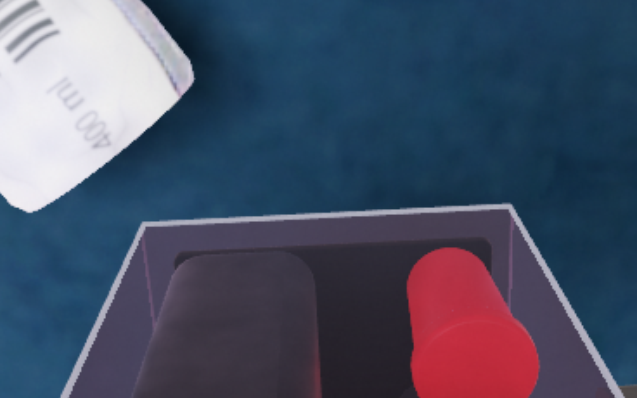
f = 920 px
The white bottle near (6, 9) has a depth from the camera of nine inches.
From the viewpoint of this photo, the spot at (101, 115) is nine inches away.
Seen from the camera, the spot at (56, 135) lies at a depth of nine inches.
The spot at (130, 40) lies at roughly nine inches from the camera.
